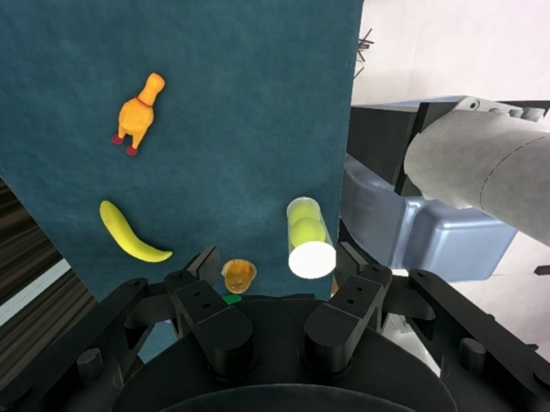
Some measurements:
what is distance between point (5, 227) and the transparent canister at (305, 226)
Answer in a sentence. It's about 88.2cm.
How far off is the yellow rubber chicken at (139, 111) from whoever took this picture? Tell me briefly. Around 31.7cm.
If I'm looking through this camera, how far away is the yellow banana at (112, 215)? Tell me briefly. Around 41.4cm.
